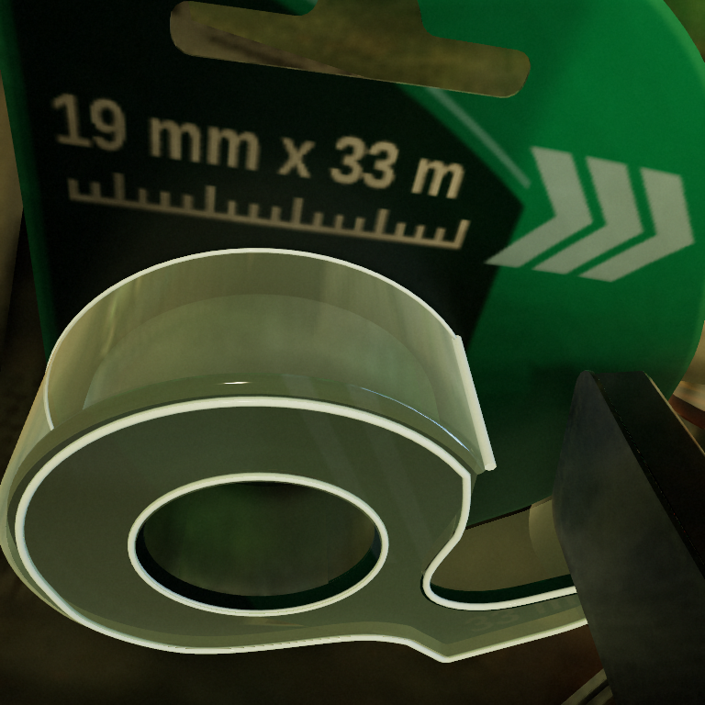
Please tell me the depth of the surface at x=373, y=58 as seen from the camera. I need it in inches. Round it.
Roughly 4 in.
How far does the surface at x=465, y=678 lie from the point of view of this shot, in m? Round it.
Approximately 0.12 m.
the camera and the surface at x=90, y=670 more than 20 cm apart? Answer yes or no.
No.
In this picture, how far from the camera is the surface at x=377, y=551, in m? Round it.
About 0.09 m from the camera.
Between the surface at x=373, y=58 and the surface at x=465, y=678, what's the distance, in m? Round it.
roughly 0.11 m
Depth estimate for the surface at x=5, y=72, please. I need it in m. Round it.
It's 0.06 m away.
